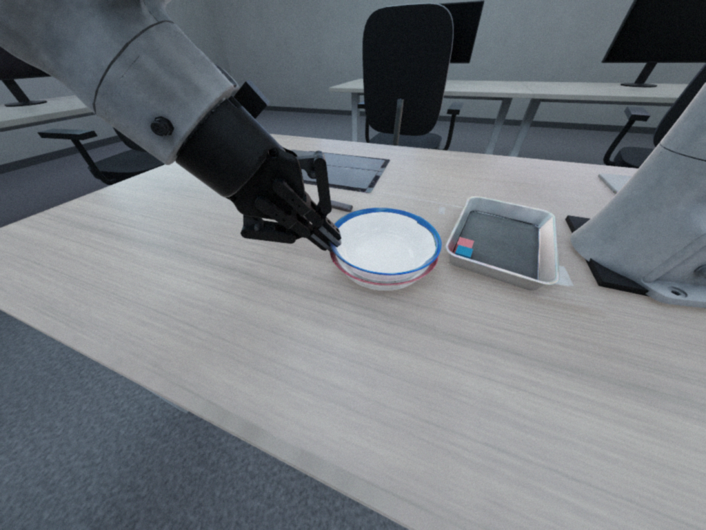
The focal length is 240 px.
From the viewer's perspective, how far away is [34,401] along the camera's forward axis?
2.962 feet

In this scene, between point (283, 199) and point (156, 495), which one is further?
point (156, 495)

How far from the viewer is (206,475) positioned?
73.9 cm

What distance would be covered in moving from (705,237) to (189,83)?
1.620 feet

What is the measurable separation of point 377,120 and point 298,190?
5.001 ft

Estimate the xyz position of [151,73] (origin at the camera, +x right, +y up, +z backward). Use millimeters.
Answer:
(-128, 121, -150)

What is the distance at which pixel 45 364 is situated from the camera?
1.010m

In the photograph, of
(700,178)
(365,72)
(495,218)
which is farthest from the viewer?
(365,72)

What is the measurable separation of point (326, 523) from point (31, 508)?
86.4 centimetres

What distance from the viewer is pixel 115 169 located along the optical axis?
4.470ft

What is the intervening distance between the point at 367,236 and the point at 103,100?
0.916 ft

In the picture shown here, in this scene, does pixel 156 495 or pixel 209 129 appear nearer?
pixel 209 129

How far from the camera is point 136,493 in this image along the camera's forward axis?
0.712 meters

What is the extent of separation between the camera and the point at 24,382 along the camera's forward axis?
3.139 ft

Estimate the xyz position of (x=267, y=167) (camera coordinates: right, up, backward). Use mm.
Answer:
(-80, 92, -223)

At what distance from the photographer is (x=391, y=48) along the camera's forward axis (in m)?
1.213

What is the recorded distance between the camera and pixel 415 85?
1.287 meters
